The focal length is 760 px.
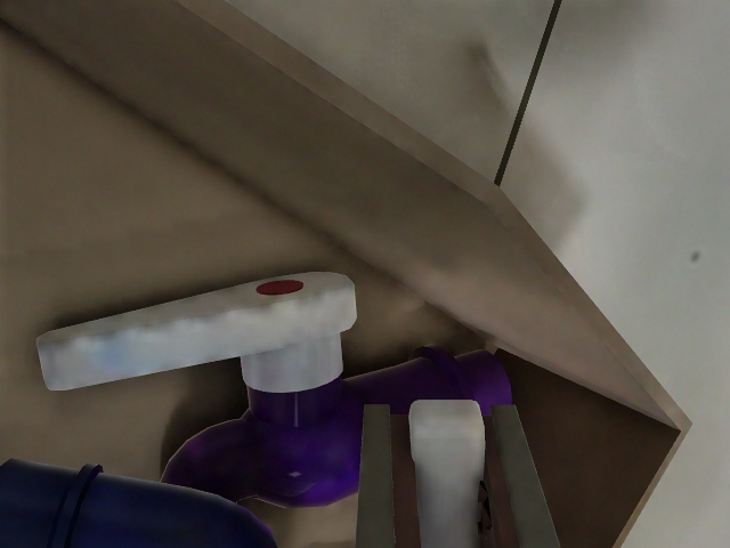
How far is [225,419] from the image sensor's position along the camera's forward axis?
6.79 inches

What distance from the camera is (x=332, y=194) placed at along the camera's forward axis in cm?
14.4

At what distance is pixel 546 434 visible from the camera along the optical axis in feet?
0.594

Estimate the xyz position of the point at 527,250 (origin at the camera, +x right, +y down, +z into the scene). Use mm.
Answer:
(27, -4, 126)

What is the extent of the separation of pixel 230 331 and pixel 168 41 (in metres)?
0.059

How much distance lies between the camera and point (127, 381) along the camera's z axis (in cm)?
15.9

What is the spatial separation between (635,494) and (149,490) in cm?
10.1

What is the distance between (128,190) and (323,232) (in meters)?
0.044

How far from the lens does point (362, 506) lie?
90mm

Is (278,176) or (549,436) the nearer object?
(278,176)

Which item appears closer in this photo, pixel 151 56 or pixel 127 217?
pixel 151 56

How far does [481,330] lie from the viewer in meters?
0.193

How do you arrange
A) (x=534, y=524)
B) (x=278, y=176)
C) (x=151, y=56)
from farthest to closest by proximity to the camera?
(x=278, y=176)
(x=151, y=56)
(x=534, y=524)

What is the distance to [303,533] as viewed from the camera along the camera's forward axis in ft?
0.631

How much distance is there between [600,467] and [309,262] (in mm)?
79

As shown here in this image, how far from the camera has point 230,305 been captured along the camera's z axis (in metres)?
0.148

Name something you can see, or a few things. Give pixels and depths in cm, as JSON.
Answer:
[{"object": "purple tap", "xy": [281, 361], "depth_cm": 15.1}]

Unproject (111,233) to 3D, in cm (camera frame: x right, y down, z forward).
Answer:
(-5.0, -0.8, 14.9)
